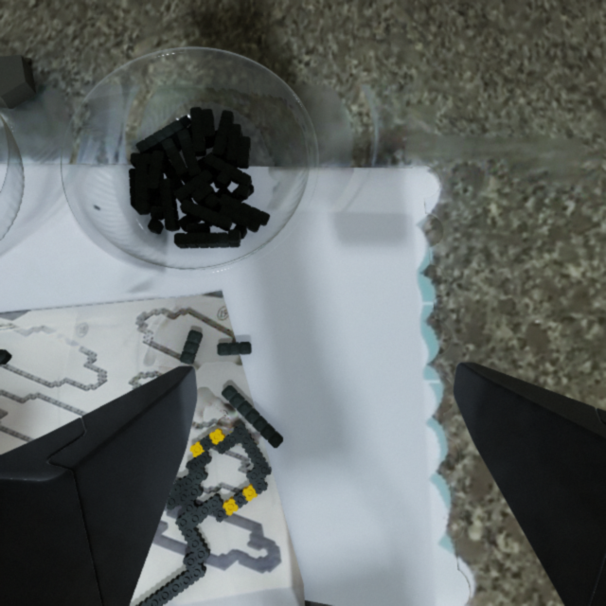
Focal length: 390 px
Of pixel (450, 144) and pixel (391, 512), the more distant from the viewpoint is pixel (450, 144).
Of the two, pixel (489, 97) and the long black block seen at (204, 176), the farther is pixel (489, 97).
The estimated distance from pixel (56, 109) to the long black block seen at (204, 176) is 14 centimetres.
